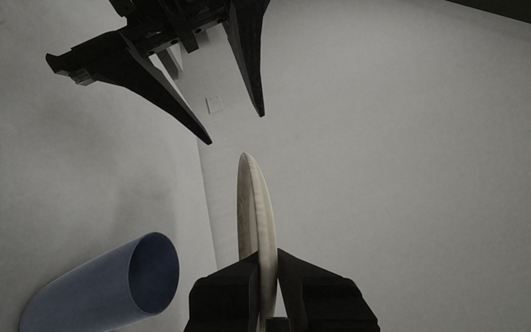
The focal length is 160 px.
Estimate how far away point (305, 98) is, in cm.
94.3
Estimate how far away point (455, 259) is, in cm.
48.7
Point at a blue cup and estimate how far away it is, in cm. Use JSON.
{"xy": [119, 274], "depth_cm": 13.7}
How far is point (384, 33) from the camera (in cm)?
120.4
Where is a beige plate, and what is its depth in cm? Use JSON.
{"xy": [250, 219], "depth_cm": 25.8}
